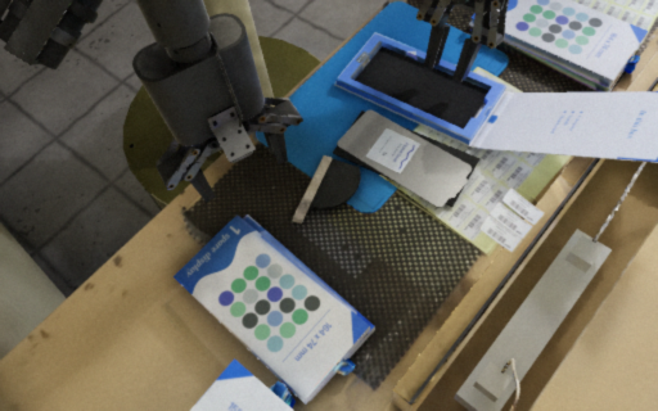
(1) Which is the far one, the glossy grey rectangular sheet at (432, 175) or the small barcode labels at (518, 227)?
Solution: It's the glossy grey rectangular sheet.
(2) Of pixel (650, 40) and the open packaging box at (602, 117), which is a longer way from the camera?
Solution: Pixel (650, 40), I'd say.
(3) What's the camera's distance to pixel (363, 292) in mm?
Solution: It's 651 mm away.
(4) The white alcohol swab packet at (399, 147) from the small barcode labels at (518, 227), distance in mm?
Solution: Estimated: 194 mm.
(5) Which is the more distant of the white alcohol swab packet at (399, 147) and pixel (162, 201)?
Solution: Pixel (162, 201), it's more distant.
(6) 1700 mm — is pixel (491, 341) closer than that to the camera? Return a boolean.
Solution: true
(7) What's the range from the camera to pixel (462, 156) in mm?
Solution: 716 mm.
(8) What's the camera depth reading for pixel (219, 81) in mm?
Solution: Close to 486 mm.
